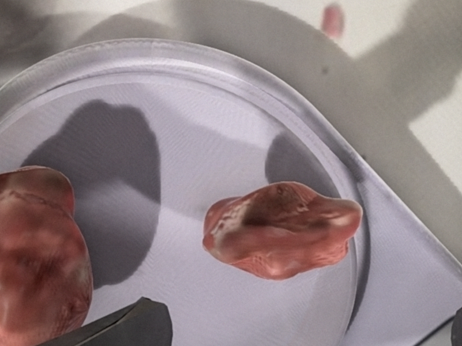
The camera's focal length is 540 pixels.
from the fingertips, is the surface at (281, 313) under 4cm away
Reply YES or NO. NO.
